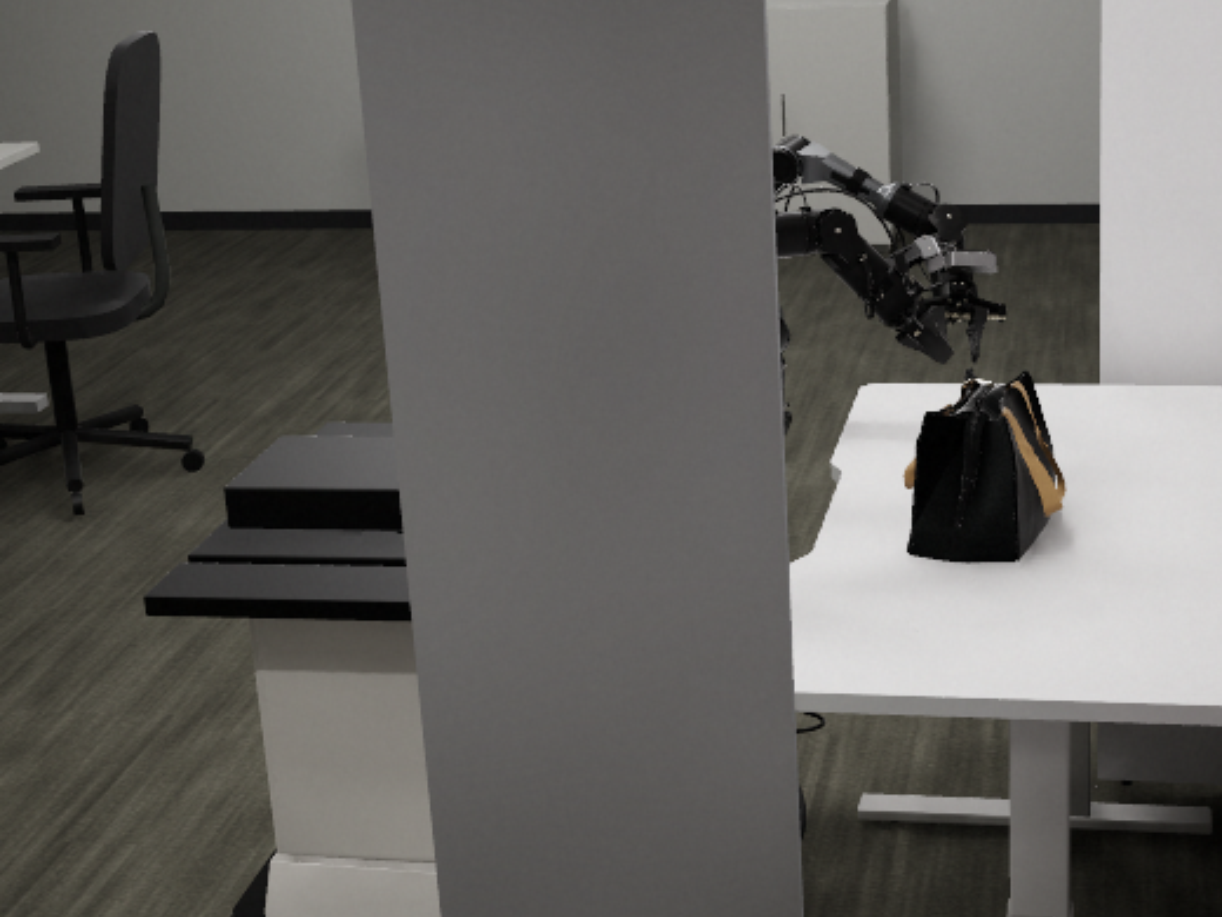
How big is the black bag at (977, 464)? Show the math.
Physical size ≈ 20.8 cm
Edge pixels: (904, 468), (1056, 461)
Size in the image = √((1056 − 904)² + (468 − 461)²) = 152 px
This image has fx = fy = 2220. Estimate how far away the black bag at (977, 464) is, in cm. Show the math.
Depth = focal length × physical size ÷ size in the image = 2220 × 20.8 ÷ 152 = 303.8 cm
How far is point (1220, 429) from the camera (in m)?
3.37
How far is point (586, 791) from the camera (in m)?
2.05
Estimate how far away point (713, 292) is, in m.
2.01
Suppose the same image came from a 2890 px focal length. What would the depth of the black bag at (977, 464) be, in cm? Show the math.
Depth = focal length × physical size ÷ size in the image = 2890 × 20.8 ÷ 152 = 395.5 cm
